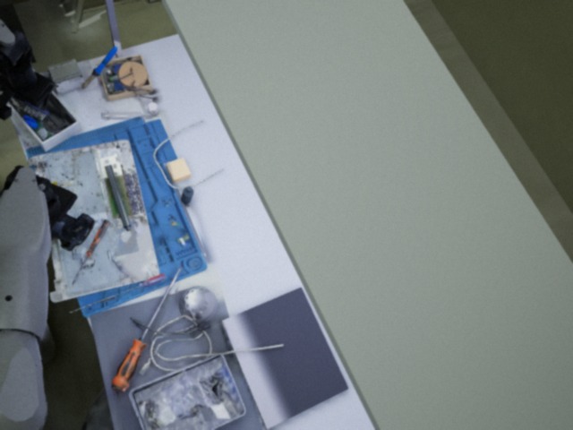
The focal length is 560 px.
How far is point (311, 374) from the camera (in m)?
1.280
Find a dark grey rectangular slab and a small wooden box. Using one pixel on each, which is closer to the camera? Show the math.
Dark grey rectangular slab: at (293, 364), depth ≈ 128.1 cm
Small wooden box: at (117, 78), depth ≈ 147.2 cm
Compare the depths: 128.1 < 147.2
Closer: dark grey rectangular slab
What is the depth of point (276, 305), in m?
1.323
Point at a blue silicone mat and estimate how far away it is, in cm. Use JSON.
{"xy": [133, 131], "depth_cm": 144.3}
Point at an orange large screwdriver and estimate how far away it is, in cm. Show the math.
Location: (128, 369)
Opposite edges: (116, 391), (146, 327)
Size in the image = √((146 − 116)² + (391 − 327)²) = 71 px
Real size ≈ 14.6 cm
Distance = focal length × real size / size in the image = 560 × 14.6 / 71 = 115.2 cm
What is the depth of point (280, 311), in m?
1.320
